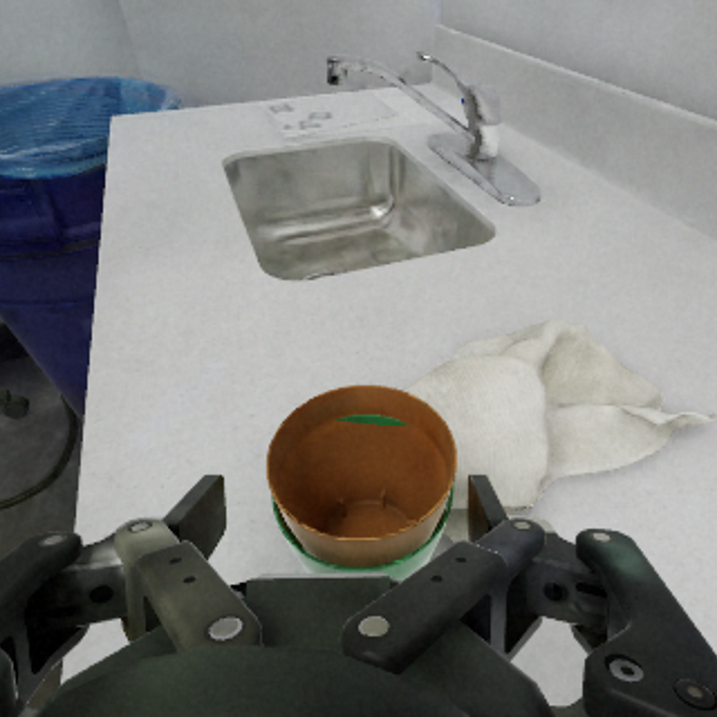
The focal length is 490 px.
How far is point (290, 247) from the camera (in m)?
0.806
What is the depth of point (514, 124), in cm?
80.6
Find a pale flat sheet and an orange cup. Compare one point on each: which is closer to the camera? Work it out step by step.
Pale flat sheet: at (314, 117), depth ≈ 84.2 cm
Orange cup: at (334, 518), depth ≈ 26.0 cm
Depths: 26.0 < 84.2
Closer: orange cup
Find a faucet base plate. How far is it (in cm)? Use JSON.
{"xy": [496, 184], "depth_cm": 60.4}
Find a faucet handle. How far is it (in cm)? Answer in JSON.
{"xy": [480, 106], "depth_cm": 60.0}
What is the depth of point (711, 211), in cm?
52.8
